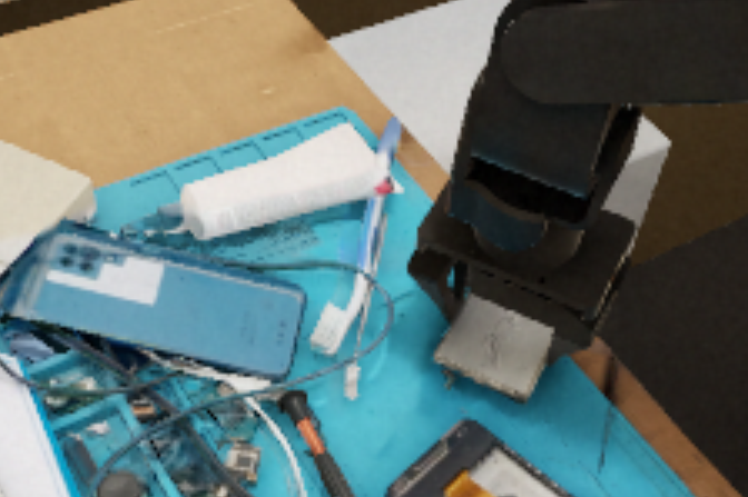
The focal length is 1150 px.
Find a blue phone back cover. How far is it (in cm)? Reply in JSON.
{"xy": [228, 318], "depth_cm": 67.0}
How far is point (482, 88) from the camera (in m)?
0.52
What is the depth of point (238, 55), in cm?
86.4
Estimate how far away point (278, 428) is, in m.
0.64
